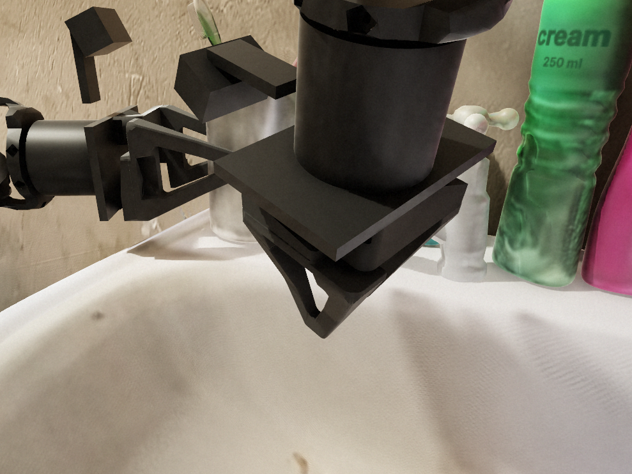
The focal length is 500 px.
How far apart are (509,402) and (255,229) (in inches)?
7.80

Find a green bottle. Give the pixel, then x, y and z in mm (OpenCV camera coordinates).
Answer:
(556, 170), at (142, -39, 296)

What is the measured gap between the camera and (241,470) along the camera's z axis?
0.328 meters

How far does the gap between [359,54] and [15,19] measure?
50.1cm

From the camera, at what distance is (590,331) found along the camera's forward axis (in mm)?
279

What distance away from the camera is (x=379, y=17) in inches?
5.52

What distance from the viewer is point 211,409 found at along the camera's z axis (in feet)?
1.133

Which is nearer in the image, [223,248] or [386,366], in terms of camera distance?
[386,366]

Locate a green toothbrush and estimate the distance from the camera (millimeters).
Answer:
(206, 23), 368 millimeters

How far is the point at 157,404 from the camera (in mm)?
324

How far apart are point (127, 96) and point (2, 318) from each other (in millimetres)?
273

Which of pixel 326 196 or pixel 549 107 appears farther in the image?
pixel 549 107

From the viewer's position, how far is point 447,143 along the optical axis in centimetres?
21.3

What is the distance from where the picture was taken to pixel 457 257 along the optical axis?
12.69 inches

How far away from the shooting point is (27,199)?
37.4 centimetres

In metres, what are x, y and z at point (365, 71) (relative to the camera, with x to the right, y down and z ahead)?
(0.015, -0.051, 0.154)

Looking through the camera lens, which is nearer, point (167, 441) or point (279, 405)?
point (167, 441)

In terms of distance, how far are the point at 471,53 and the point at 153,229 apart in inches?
13.80

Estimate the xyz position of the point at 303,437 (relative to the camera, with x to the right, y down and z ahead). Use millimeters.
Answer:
(-9, 140, 352)
